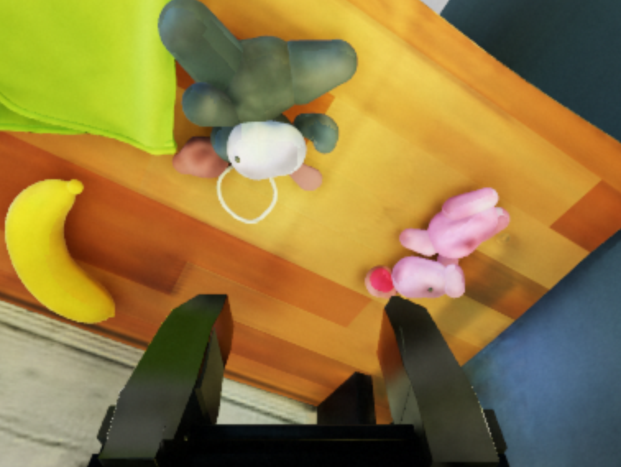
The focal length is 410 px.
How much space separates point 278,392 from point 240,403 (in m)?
0.031

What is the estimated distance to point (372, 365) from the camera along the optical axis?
0.276 m

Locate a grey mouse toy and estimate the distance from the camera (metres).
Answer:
[247,127], 0.153 metres

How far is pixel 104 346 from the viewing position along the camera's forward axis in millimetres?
257

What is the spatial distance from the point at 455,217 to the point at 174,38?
13.7cm

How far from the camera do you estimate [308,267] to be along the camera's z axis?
227mm

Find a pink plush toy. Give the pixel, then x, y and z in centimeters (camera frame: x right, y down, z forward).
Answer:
(459, 234), at (6.9, 0.0, 18.8)

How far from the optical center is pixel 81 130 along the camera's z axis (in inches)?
6.52

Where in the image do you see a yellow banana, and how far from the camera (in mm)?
[30, 257], 194 mm

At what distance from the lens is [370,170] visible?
0.192m

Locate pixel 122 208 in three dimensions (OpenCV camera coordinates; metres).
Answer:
(-0.095, -0.013, 0.206)

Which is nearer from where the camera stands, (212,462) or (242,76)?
(212,462)

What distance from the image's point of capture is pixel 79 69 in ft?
0.525

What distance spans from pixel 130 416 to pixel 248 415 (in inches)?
7.64

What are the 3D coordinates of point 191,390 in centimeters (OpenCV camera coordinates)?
(-2.9, 3.9, 10.0)

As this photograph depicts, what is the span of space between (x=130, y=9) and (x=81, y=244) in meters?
0.127

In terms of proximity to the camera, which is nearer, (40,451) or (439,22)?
(439,22)

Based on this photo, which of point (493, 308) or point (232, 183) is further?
point (493, 308)

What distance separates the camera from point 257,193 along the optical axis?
0.200m

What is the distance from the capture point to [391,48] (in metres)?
0.162
